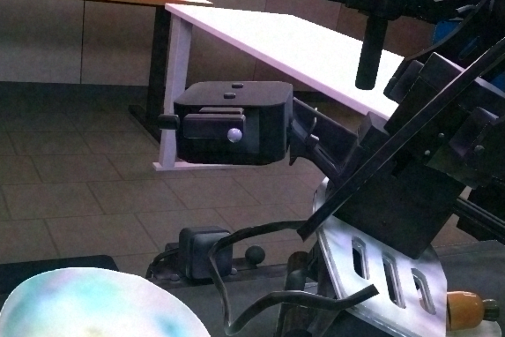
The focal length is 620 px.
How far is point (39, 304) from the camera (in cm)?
35.0
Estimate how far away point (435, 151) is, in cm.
23.3
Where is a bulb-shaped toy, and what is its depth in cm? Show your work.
Position in the image: (467, 317)
Edges: (472, 292), (472, 329)
Span in the image = 329 - 292 = 37 px
True span ≈ 3.2 cm
Depth = focal length · true span / span in the image = 620 · 3.2 / 37 = 53.6 cm
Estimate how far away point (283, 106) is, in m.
0.249
